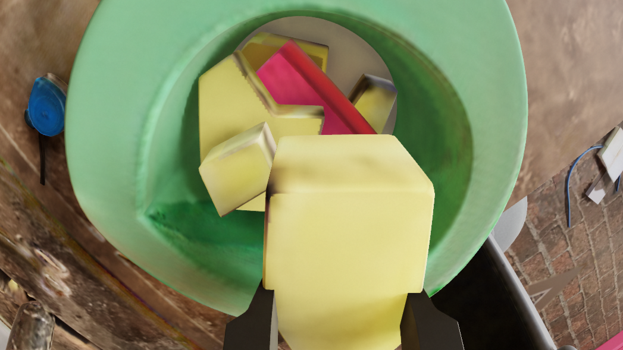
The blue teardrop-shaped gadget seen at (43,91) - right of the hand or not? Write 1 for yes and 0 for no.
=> 0
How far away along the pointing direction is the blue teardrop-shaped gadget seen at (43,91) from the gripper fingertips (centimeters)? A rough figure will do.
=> 19 centimeters
